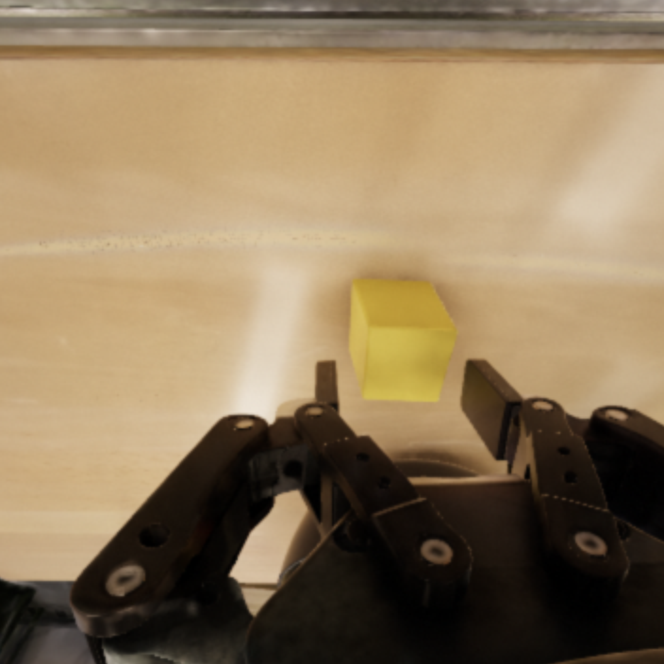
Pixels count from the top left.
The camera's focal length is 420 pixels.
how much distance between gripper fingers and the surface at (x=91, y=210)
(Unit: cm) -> The straight-line distance between the gripper tips and the surface at (x=91, y=210) is 13.0 cm.
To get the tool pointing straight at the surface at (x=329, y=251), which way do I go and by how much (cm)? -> The gripper is lined up with the surface at (x=329, y=251) once it moves 2.5 cm left and 4.7 cm up.
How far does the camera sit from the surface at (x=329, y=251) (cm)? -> The surface at (x=329, y=251) appears at a camera distance of 16.4 cm.
